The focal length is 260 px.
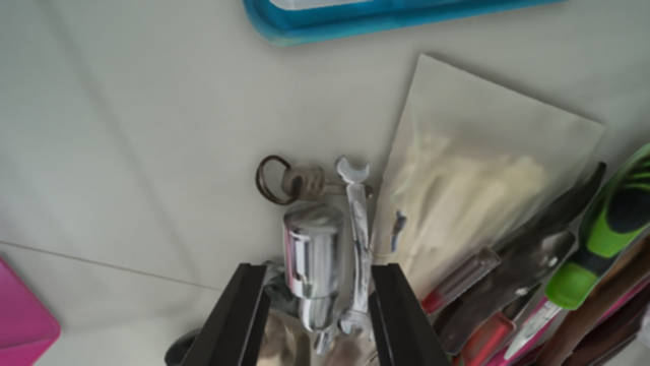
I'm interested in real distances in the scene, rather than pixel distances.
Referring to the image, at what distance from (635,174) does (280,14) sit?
0.590 feet

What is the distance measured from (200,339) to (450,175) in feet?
0.397

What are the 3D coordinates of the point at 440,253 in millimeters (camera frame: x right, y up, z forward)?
(64, -39, 147)

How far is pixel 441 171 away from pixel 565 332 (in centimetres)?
14.3

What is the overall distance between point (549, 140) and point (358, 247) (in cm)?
10.9

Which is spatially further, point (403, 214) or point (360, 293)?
point (360, 293)

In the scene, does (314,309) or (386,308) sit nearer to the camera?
(386,308)

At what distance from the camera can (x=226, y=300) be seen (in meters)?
0.095

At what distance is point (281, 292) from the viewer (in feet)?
0.490

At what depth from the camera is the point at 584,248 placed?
5.62 inches

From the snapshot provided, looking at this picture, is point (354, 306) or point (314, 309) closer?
point (314, 309)

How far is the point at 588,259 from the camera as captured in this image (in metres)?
0.141

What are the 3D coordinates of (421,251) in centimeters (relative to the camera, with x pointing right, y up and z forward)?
(5.4, -3.8, 14.6)

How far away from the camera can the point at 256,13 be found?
0.107 meters

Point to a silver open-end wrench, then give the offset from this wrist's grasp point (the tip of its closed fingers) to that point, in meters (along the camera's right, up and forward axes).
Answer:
[341,168], offset (0.011, 0.052, 0.016)

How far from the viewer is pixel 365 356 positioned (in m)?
0.176

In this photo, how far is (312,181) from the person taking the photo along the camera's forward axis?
0.454ft

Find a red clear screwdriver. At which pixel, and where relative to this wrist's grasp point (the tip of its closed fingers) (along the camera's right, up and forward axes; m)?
(463, 273), offset (0.078, -0.005, 0.024)

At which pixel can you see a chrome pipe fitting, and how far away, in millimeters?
(318, 244), 120 millimeters

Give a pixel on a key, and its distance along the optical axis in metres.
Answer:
[297,183], 0.139 metres

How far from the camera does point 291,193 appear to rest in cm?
14.1
